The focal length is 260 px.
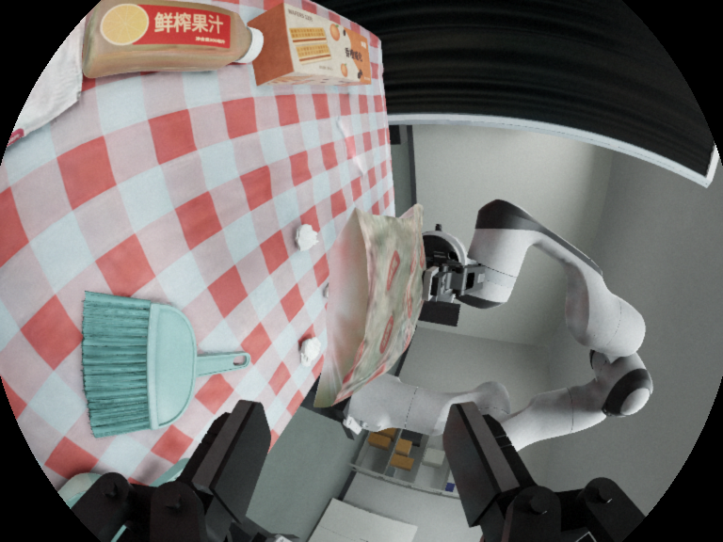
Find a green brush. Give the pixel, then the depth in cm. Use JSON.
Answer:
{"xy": [158, 355], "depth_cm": 16.3}

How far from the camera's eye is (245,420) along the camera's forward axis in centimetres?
6.2

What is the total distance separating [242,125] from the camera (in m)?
0.219

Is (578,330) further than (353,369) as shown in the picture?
Yes

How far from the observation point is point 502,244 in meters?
0.349

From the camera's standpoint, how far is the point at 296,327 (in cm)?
35.7

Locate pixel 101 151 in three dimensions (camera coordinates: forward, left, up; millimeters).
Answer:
(100, 181, 83)

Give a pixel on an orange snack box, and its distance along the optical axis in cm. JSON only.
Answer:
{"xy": [337, 60], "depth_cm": 25.4}

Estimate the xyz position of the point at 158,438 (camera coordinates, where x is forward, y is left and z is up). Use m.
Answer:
(0.157, 0.194, -0.160)

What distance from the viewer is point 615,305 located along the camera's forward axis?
28.6 centimetres

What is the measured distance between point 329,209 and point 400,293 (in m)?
0.292

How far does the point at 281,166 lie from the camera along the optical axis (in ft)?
0.917

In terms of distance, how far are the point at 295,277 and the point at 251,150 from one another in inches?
6.99

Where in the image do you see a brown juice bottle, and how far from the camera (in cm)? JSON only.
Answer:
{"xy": [207, 36], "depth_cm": 11.2}

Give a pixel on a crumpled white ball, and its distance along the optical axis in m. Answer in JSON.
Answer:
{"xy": [302, 242], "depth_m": 0.330}

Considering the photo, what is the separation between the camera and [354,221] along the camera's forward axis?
90 mm

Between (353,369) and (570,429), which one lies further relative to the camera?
(570,429)

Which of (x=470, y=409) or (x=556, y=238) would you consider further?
(x=556, y=238)

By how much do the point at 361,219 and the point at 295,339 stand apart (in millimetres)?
313

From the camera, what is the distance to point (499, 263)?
0.354m

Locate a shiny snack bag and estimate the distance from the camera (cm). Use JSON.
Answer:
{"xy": [371, 284], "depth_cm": 9.2}

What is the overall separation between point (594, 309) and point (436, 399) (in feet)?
1.240
